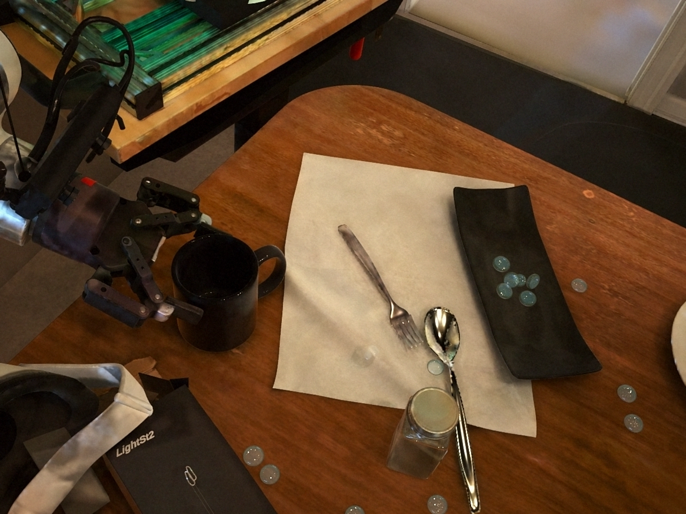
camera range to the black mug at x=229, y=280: 72.1 centimeters
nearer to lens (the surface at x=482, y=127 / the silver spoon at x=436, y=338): the silver spoon at x=436, y=338
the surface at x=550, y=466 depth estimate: 66.2 centimeters
